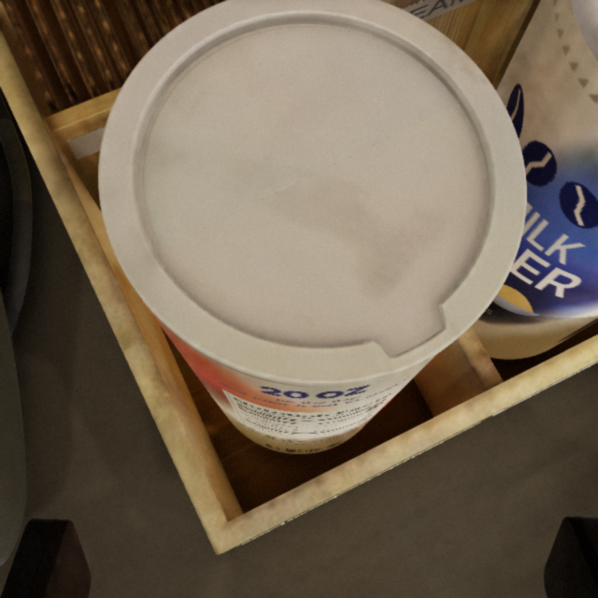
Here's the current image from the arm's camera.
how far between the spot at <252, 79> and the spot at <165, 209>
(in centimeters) It's about 3.1 centimeters.
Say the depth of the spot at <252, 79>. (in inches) The depth is 5.0 inches.
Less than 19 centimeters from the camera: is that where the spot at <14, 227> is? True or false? false
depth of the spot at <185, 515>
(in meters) About 0.280 meters.
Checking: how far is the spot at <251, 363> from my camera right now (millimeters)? Roughly 109 millimeters.
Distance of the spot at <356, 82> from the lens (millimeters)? 128 millimeters.
